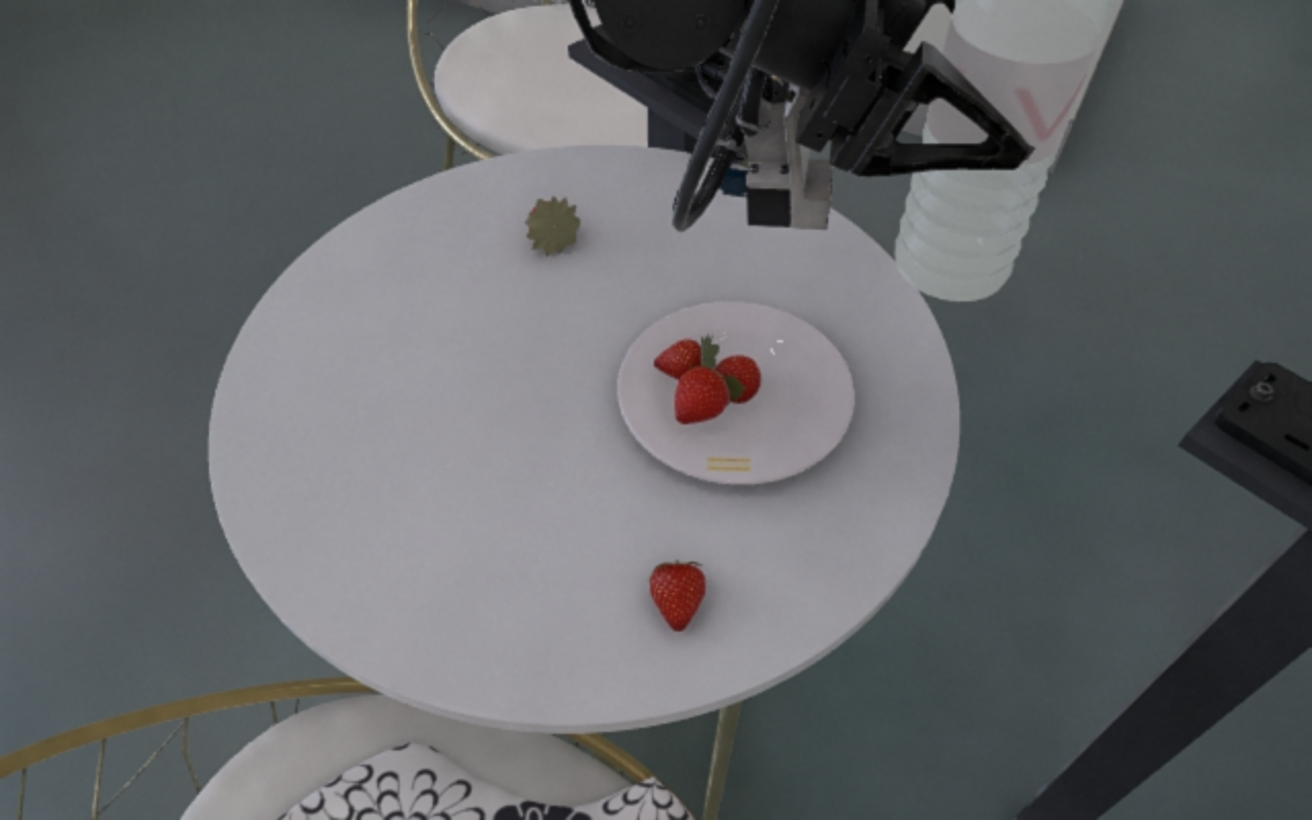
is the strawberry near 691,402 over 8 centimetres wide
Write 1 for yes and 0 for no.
0
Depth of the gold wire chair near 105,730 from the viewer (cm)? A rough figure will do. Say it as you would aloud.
sixty-three centimetres
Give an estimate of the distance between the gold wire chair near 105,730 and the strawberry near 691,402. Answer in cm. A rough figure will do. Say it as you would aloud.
forty-five centimetres
